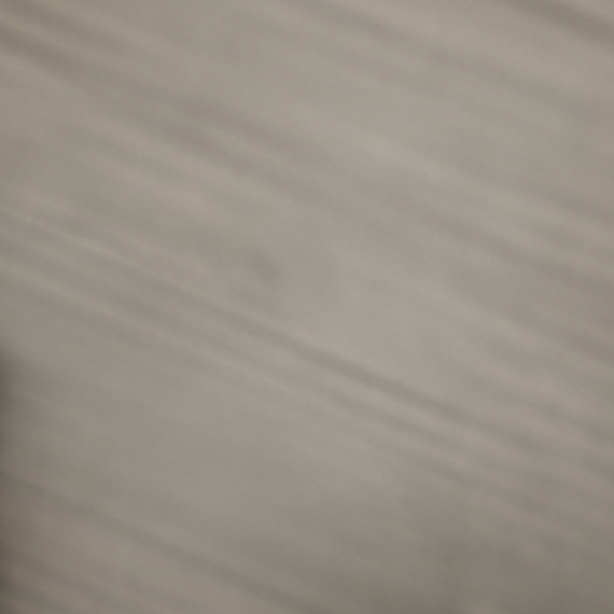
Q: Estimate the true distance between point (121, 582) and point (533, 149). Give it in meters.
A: 0.094
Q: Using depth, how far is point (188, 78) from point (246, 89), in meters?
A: 0.009
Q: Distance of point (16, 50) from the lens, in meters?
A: 0.232
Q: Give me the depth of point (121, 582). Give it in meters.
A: 0.228
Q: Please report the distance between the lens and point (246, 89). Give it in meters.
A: 0.228
